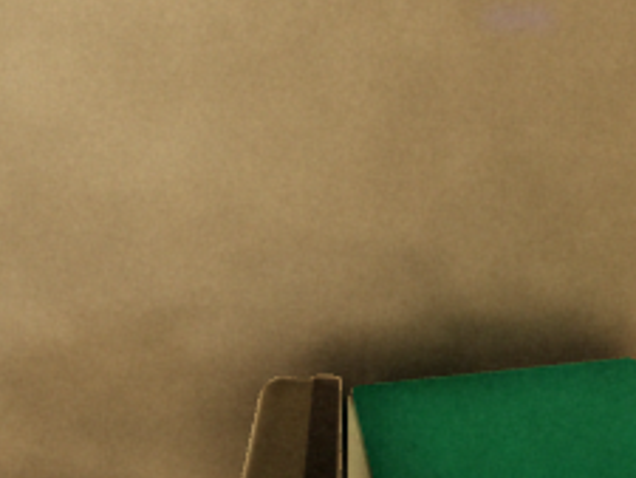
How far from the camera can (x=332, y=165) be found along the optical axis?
0.071m

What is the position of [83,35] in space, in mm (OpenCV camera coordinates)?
(-17, -15, 61)

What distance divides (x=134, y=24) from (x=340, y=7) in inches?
0.60

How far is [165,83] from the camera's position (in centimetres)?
6.4

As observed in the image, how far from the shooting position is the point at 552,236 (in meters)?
0.078

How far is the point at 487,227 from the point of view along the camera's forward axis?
0.250 feet

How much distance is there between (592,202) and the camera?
0.250 ft

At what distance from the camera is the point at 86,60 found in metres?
0.062

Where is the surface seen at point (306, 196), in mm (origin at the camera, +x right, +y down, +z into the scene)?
(-1, -4, 72)

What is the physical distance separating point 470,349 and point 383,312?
0.41 inches

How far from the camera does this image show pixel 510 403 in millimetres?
79

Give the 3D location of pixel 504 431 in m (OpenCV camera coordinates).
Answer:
(0.016, 0.017, 0.076)

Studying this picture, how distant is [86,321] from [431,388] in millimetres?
32

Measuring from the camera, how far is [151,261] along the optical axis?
0.073 metres

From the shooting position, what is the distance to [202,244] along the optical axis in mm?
73
